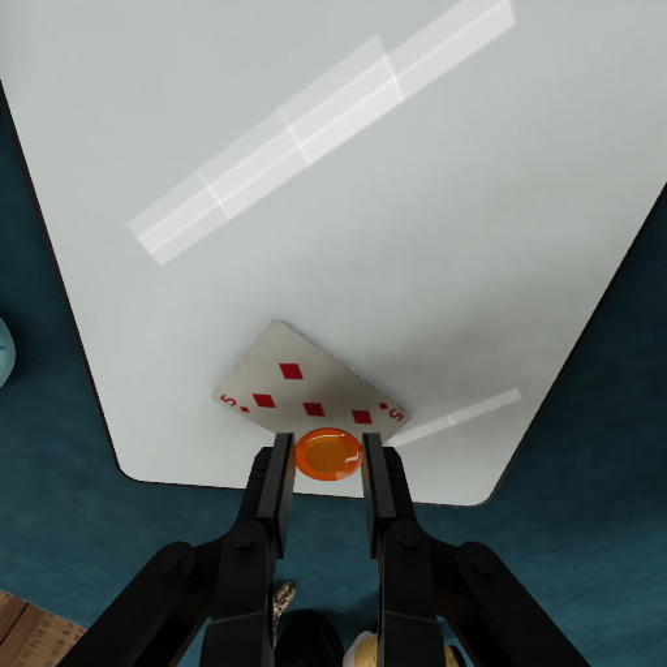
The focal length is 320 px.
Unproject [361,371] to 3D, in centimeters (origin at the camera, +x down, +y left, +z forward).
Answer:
(1.8, -1.3, 15.1)

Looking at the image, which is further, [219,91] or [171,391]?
[171,391]

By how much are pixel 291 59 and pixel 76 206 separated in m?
0.09

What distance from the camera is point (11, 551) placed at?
0.24 meters

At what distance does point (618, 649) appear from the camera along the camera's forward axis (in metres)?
0.32

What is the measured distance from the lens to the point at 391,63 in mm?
96

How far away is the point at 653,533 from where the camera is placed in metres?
0.22

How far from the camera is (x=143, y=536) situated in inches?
8.95

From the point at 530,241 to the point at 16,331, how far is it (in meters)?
0.23

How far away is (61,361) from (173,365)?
0.191 feet

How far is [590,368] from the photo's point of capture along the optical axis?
15.5cm

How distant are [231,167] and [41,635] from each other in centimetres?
77.4

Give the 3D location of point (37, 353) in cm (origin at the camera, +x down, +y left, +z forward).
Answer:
(1.0, 14.4, 15.3)

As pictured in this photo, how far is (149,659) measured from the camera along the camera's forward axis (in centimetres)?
8.0

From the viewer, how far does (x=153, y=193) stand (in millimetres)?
114

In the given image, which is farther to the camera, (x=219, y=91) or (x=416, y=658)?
(x=219, y=91)

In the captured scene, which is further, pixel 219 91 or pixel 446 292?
pixel 446 292
